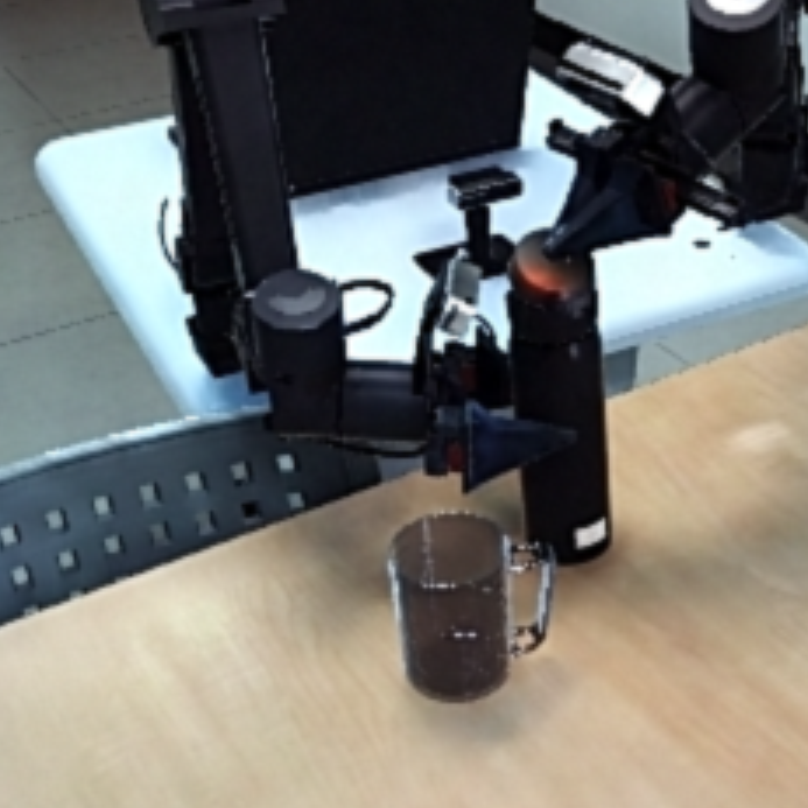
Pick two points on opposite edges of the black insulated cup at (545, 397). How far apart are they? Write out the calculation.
Actual size ≈ 6.4 cm
Edge pixels: (511, 399), (604, 394)
Apparent size = √((604 - 511)² + (399 - 394)²) = 93 px
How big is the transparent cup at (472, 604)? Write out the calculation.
Actual size ≈ 11.8 cm
Edge pixels: (472, 515), (472, 698)
Apparent size = 698 - 515 = 183 px
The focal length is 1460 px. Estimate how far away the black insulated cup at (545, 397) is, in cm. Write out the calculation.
Depth = focal length × actual size / apparent size = 1460 × 6.4 / 93 = 100.5 cm
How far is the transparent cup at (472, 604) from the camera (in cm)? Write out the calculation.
Depth = focal length × actual size / apparent size = 1460 × 11.8 / 183 = 94.1 cm
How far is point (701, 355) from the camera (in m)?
2.788
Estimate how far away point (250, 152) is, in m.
1.014
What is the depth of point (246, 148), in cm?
101.3
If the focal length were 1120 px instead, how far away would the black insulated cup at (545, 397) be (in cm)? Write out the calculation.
Depth = focal length × actual size / apparent size = 1120 × 6.4 / 93 = 77.1 cm
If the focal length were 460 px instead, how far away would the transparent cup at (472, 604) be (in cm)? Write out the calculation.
Depth = focal length × actual size / apparent size = 460 × 11.8 / 183 = 29.7 cm
